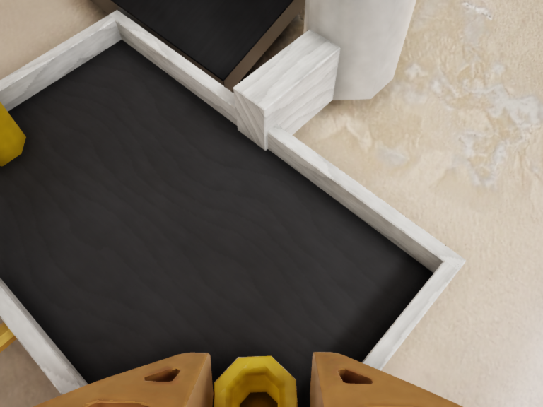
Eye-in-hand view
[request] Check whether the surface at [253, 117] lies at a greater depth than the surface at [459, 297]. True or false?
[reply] False.
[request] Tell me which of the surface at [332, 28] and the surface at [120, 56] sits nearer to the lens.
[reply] surface at [332, 28]
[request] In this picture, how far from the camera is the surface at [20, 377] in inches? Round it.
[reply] 6
